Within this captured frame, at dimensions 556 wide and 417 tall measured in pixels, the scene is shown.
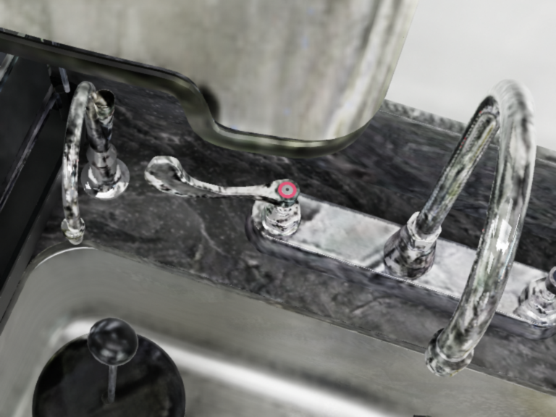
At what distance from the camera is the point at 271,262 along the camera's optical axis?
70.4 centimetres

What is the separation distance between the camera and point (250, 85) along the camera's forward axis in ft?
1.094

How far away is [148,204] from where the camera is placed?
716mm

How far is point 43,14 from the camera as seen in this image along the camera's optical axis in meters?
0.321

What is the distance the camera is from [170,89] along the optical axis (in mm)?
342

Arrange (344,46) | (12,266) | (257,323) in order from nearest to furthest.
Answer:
(344,46)
(12,266)
(257,323)

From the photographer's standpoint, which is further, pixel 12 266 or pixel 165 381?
pixel 12 266

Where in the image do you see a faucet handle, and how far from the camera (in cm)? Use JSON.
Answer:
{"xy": [158, 171], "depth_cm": 61.8}

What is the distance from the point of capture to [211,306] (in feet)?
2.445

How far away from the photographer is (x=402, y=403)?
79.3 cm

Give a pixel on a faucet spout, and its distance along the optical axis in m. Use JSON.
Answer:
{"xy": [488, 272], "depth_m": 0.410}

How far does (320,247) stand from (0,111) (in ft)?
0.819

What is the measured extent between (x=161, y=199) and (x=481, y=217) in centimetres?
25.5

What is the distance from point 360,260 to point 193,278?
12.8 centimetres

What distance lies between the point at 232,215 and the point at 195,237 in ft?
0.112

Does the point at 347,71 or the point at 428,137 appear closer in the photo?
the point at 347,71

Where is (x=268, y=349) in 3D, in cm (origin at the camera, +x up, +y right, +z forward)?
(-12.1, -0.8, 78.9)

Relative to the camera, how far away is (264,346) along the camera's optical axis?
786 millimetres

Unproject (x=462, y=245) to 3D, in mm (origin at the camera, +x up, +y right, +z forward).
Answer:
(-28, 140, 698)
